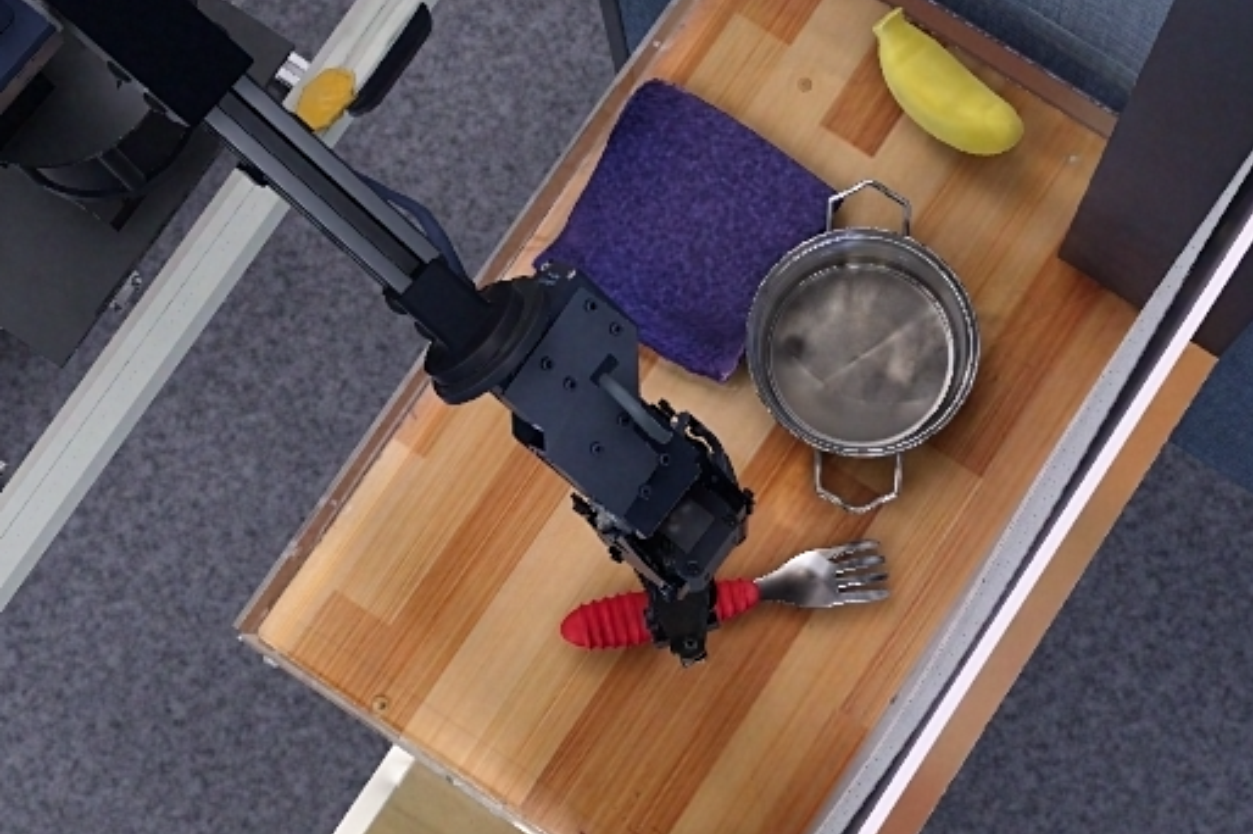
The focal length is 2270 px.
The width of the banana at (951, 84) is 3.2 cm.
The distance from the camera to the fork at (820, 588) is 98.2 cm.
